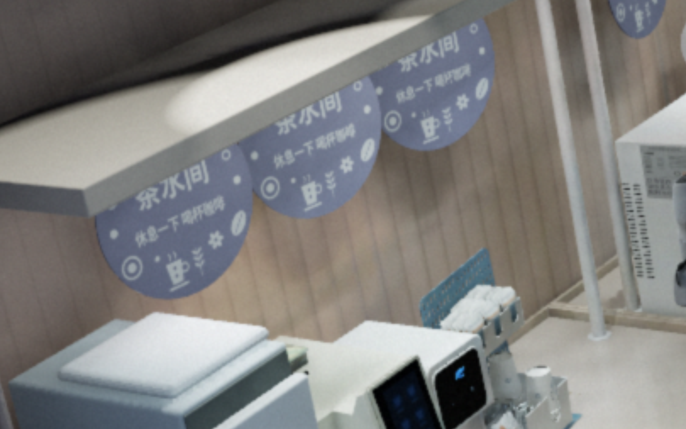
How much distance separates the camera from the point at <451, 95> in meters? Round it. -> 4.0 m
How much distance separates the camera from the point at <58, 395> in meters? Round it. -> 3.2 m
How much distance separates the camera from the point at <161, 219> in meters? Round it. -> 3.4 m
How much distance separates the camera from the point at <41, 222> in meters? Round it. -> 3.4 m
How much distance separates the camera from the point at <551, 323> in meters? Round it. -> 4.5 m
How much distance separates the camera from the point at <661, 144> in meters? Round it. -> 4.2 m
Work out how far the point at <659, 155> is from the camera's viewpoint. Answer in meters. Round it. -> 4.2 m
